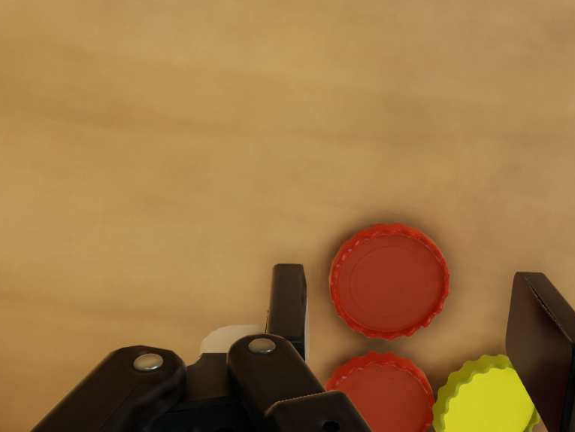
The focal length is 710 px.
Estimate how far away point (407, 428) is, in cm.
20.1
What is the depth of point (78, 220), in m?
0.182
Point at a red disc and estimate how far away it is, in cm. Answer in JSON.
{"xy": [397, 298], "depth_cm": 18.9}
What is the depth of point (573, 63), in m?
0.178
